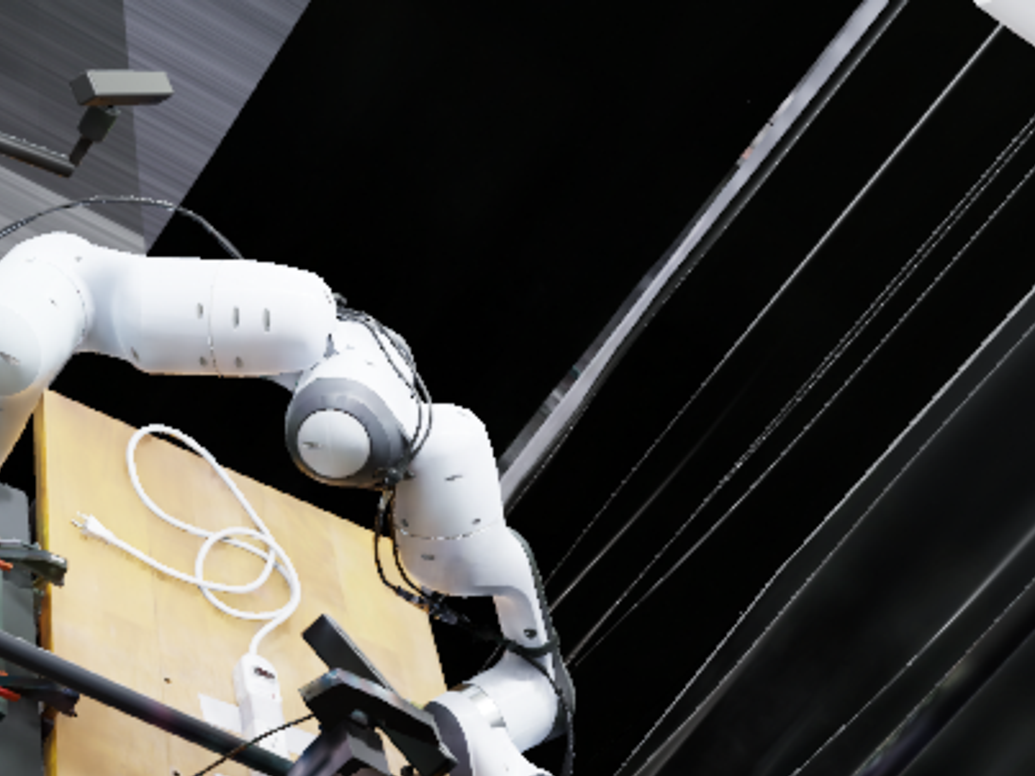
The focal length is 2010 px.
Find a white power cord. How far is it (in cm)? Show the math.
Location: (109, 538)
Opposite edges: (131, 482), (298, 601)
Apparent size = √((298 - 131)² + (601 - 482)²) = 205 px
True size ≈ 26.9 cm
Distance from the camera = focal length · true size / apparent size = 2010 · 26.9 / 205 = 263.8 cm
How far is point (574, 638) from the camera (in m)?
2.688
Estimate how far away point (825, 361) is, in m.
2.440
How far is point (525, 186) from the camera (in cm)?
266.9
